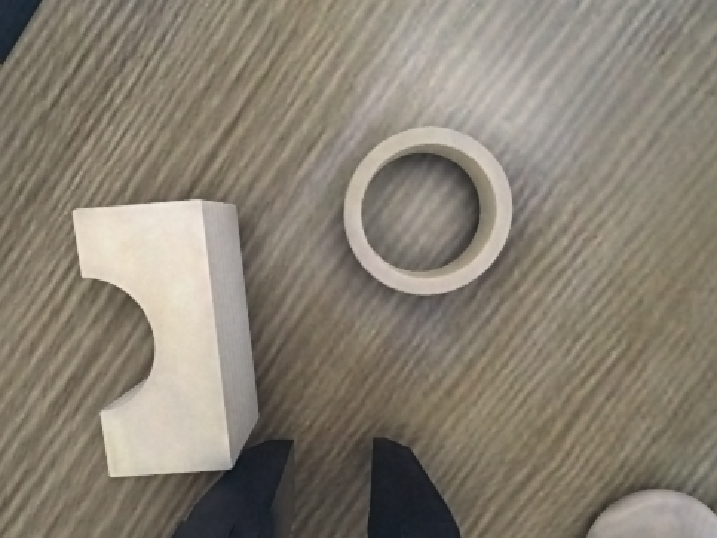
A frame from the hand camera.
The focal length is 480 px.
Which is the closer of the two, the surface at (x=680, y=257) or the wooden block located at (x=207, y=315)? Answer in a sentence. When the surface at (x=680, y=257) and the wooden block located at (x=207, y=315) are compared by distance to the camera, the closer is the wooden block located at (x=207, y=315).
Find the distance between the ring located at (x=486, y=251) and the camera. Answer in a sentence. The estimated depth of the ring located at (x=486, y=251) from the camera is 12.0 cm.
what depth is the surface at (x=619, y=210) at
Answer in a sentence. From the lens, the surface at (x=619, y=210) is about 13.4 cm away.
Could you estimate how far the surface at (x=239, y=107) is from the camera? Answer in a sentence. The surface at (x=239, y=107) sits 13.1 cm from the camera.
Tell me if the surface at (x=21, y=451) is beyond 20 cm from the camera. No
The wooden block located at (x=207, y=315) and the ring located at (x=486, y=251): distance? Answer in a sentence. Taking depth into account, the wooden block located at (x=207, y=315) and the ring located at (x=486, y=251) are 6.8 cm apart.
